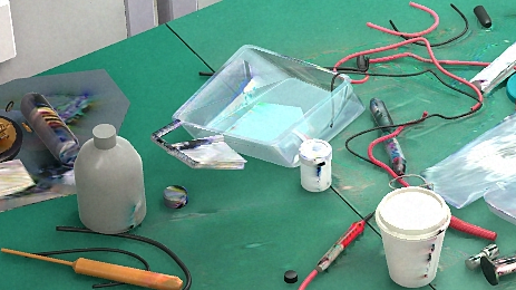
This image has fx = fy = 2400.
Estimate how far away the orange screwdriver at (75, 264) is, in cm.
284.1
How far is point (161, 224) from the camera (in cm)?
275.7
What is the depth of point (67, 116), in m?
2.904
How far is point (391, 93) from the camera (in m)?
2.923
